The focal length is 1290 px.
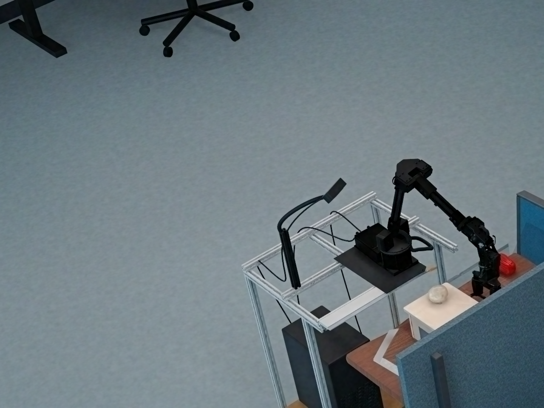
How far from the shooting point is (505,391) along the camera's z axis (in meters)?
3.189

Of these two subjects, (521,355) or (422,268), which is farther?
(422,268)

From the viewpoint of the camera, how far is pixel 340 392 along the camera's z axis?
3881 millimetres

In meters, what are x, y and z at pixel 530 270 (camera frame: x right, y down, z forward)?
(0.620, 0.159, 3.102)

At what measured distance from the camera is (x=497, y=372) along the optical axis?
10.317ft

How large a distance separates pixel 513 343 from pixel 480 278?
293mm

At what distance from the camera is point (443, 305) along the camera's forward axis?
132.83 inches

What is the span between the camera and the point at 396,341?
3.451m

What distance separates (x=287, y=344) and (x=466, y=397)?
3.248ft

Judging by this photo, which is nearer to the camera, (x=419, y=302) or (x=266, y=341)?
(x=419, y=302)

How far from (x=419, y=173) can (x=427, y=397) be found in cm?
65.6

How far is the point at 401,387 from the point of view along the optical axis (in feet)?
9.820

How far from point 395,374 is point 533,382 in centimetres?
35.3

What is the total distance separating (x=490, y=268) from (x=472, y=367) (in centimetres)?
36.7

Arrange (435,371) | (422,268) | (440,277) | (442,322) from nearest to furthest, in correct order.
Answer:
(435,371), (442,322), (422,268), (440,277)

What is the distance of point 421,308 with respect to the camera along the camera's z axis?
3.383 metres

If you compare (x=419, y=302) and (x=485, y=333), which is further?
(x=419, y=302)

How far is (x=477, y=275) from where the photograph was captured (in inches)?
133.96

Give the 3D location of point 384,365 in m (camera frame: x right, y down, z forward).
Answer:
(0.293, 0.422, 3.379)

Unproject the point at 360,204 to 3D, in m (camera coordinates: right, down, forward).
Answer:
(0.275, 0.001, 4.018)

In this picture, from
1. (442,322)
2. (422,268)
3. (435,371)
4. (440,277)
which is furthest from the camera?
(440,277)

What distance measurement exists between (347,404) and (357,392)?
0.046 m

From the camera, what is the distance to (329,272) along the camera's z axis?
374.5cm
